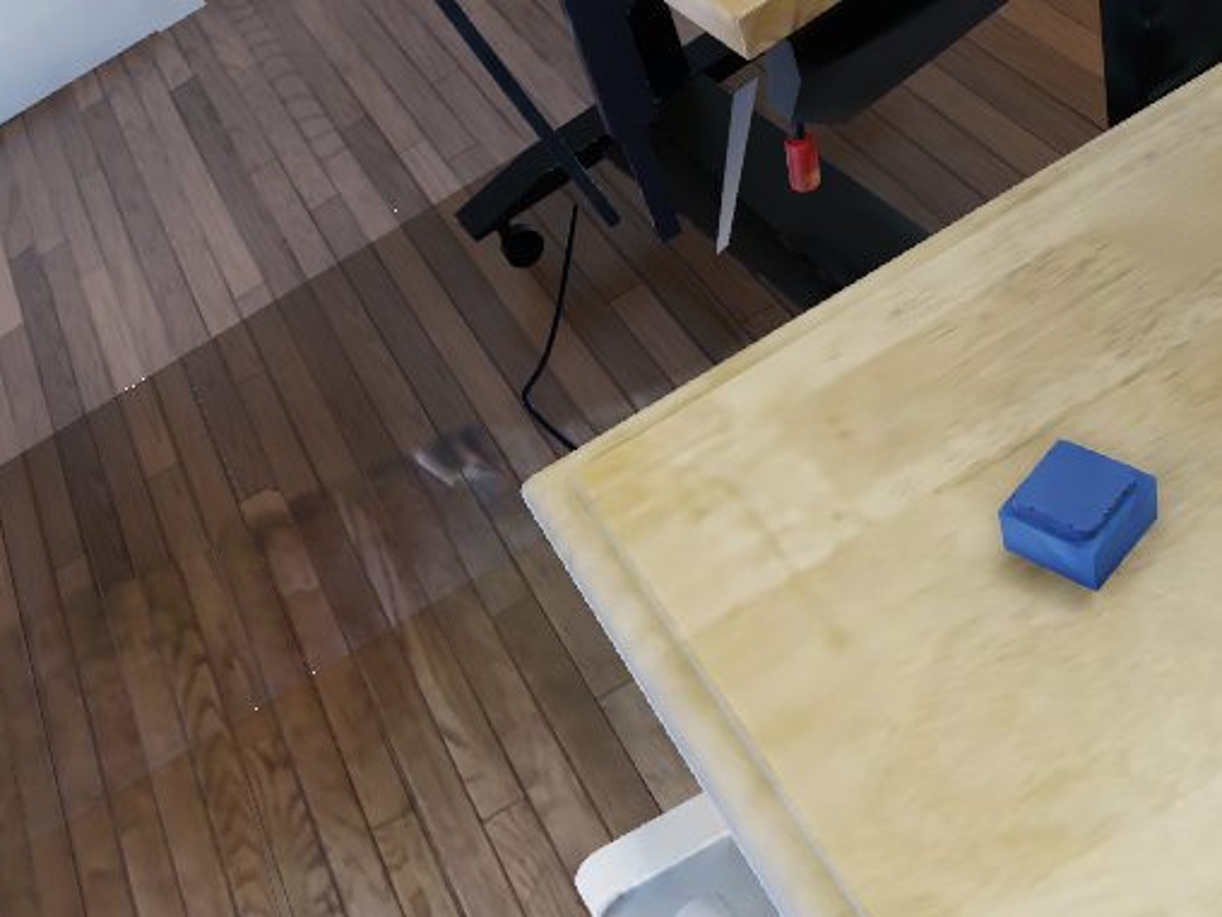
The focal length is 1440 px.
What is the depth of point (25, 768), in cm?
184.6
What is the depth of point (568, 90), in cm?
230.1
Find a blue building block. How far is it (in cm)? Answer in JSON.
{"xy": [1081, 513], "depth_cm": 41.1}
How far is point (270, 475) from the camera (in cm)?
201.3
